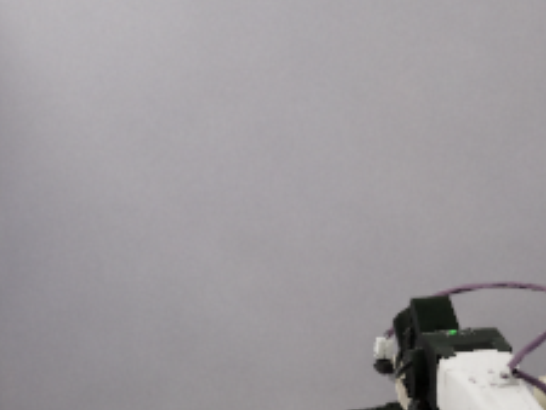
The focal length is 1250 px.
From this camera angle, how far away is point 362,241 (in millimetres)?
1619

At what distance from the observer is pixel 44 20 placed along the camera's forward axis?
1.694m

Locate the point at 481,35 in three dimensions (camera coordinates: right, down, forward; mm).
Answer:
(250, -203, 1514)

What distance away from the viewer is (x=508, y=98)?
1521 mm

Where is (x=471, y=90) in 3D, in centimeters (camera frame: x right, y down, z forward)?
(24.1, -13.8, 153.2)

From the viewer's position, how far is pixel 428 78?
1.546m

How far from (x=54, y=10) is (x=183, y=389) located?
1.809 ft

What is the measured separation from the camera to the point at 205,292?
1704 mm

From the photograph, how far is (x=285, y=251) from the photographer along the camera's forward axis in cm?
165.5

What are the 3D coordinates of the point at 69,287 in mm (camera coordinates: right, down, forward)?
(-291, 118, 1769)

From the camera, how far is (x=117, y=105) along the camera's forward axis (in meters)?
1.686

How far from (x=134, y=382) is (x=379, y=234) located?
0.427 meters

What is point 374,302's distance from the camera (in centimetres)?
163.2

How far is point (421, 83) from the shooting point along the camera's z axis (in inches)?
61.02
